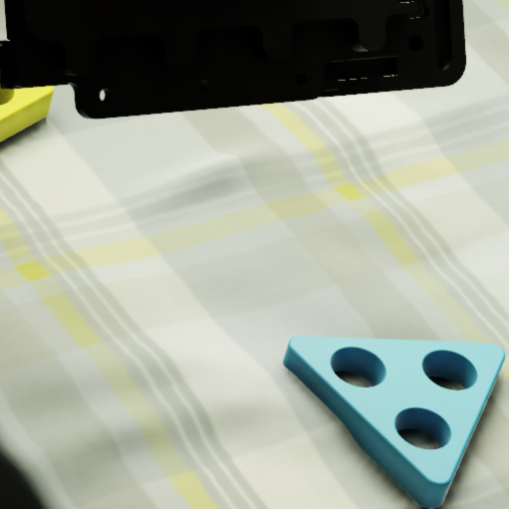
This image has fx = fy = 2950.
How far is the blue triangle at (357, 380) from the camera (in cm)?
66.2
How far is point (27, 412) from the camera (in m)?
0.656
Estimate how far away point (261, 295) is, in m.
0.698
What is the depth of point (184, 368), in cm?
66.8
